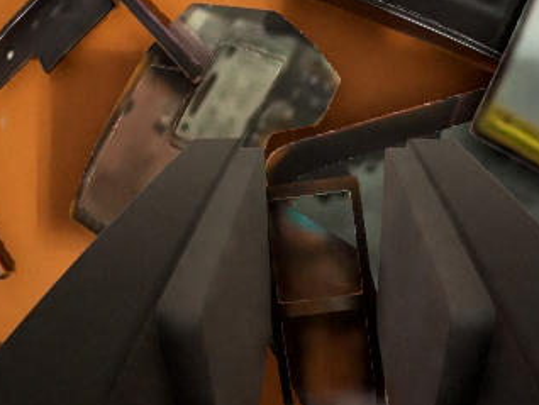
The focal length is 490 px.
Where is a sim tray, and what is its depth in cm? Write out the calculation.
Position in the image: (316, 344)
Edge pixels: (271, 322), (376, 310)
Size in the image = √((376 - 271)² + (322 - 310)²) = 106 px
Physical size ≈ 1.5 cm
Distance = focal length · physical size / size in the image = 490 · 1.5 / 106 = 6.9 cm
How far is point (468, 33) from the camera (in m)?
0.12
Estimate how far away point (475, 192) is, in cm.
4.5
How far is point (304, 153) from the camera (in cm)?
11.4
